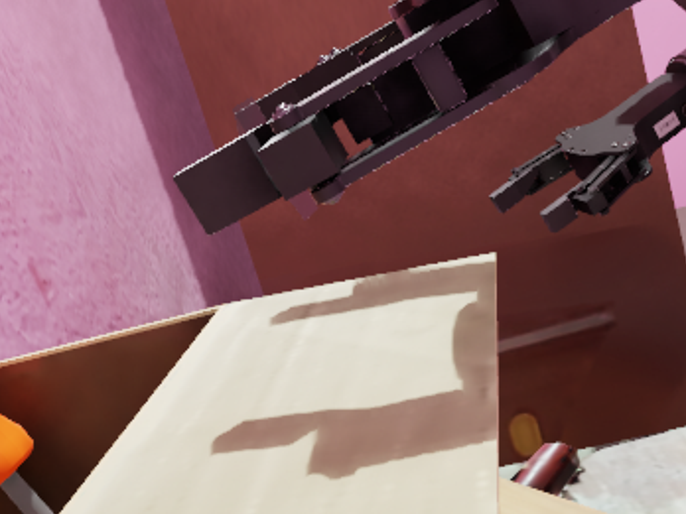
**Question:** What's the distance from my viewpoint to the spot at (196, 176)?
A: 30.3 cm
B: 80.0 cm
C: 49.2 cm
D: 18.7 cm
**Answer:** D: 18.7 cm

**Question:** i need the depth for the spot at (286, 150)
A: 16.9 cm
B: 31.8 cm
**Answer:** A: 16.9 cm

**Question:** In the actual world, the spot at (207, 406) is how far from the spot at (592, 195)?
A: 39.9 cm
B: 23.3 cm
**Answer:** A: 39.9 cm

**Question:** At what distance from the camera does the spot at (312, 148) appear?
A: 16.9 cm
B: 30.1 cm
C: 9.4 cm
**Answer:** A: 16.9 cm

